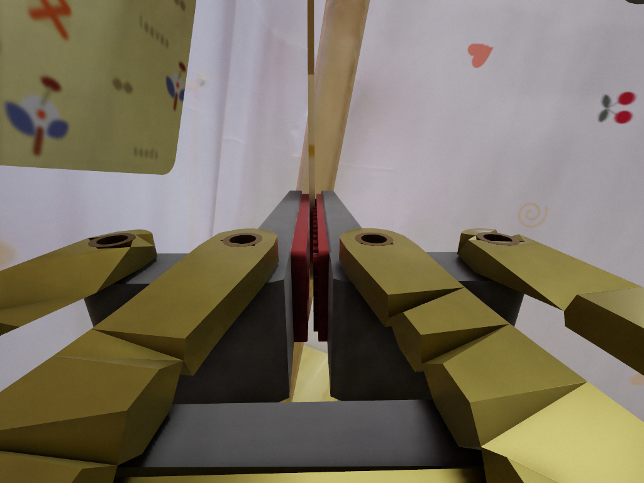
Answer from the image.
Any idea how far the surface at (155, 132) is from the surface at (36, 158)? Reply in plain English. From the surface at (155, 132) to the surface at (36, 158) it is 1.5 inches.
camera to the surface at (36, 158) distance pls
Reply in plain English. Measured from the camera, the surface at (36, 158) is 2.6 inches away.
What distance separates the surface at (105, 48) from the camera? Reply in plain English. By my estimate, the surface at (105, 48) is 2.9 inches from the camera.
